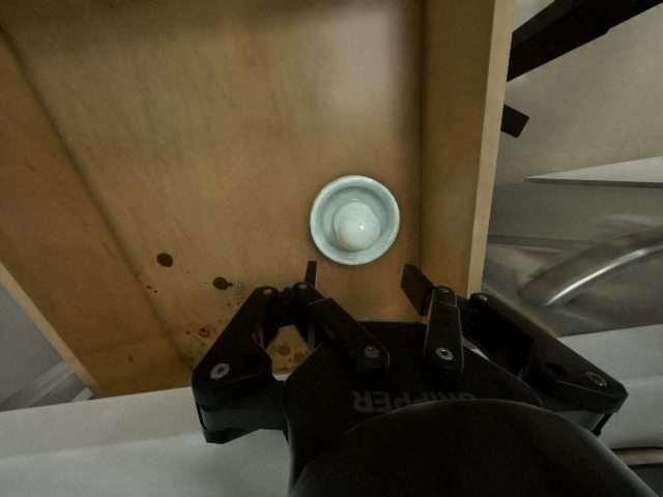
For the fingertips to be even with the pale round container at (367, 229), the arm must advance 2.6 centimetres.
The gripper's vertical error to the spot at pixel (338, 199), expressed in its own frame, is 4.7 centimetres up.
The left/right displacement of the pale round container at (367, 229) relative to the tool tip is 1.0 centimetres to the right.
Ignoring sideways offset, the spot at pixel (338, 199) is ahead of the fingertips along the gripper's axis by 8.3 centimetres.
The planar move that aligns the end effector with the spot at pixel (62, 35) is 25.9 centimetres to the left and 18.9 centimetres up.
